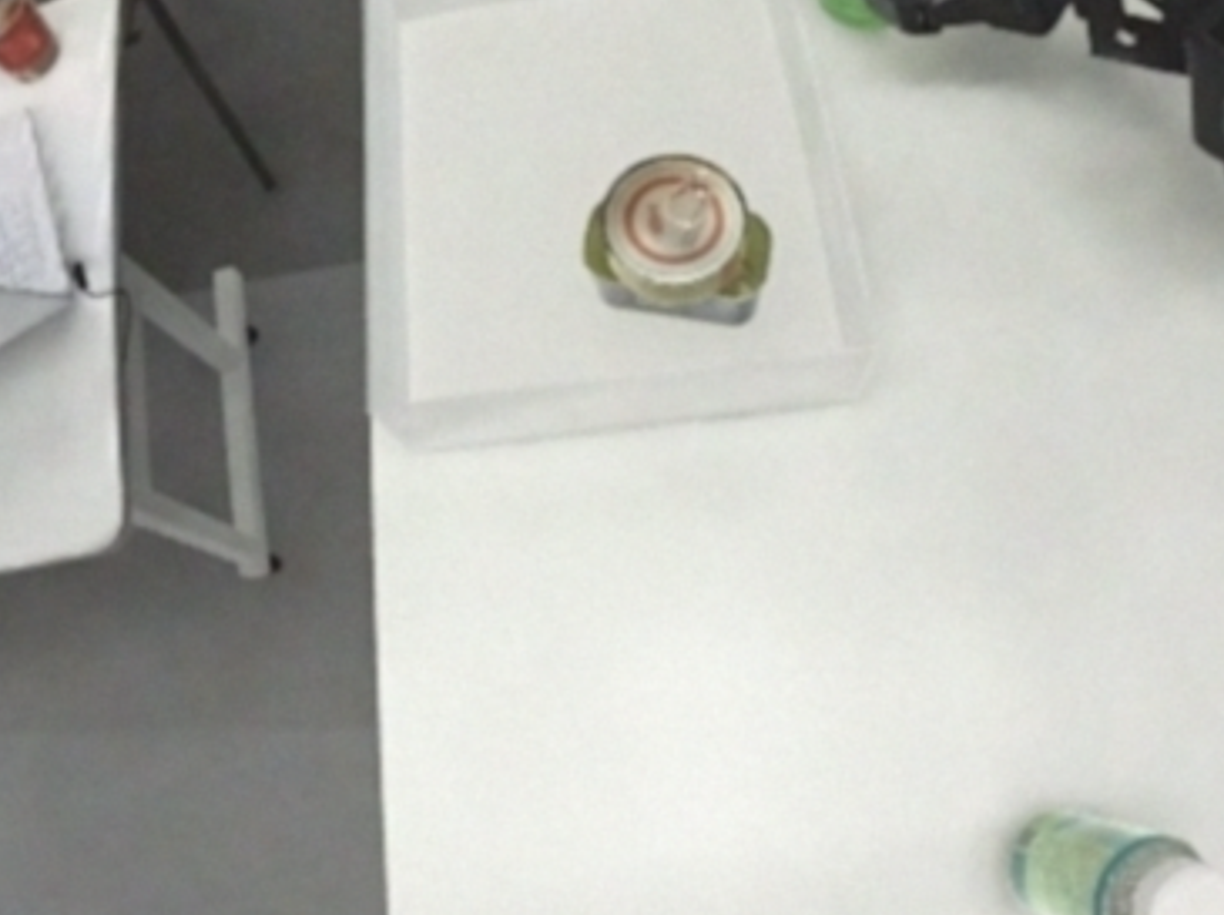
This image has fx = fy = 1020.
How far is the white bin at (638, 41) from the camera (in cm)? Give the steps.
Physical size ≈ 27.1 cm
Opposite edges: (365, 189), (831, 135)
Apparent size = √((831 - 365)² + (189 - 135)²) = 469 px
Depth = focal length · physical size / apparent size = 1020 · 27.1 / 469 = 58.9 cm
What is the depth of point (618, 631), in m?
0.554
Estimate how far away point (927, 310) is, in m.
0.558
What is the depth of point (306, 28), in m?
1.690
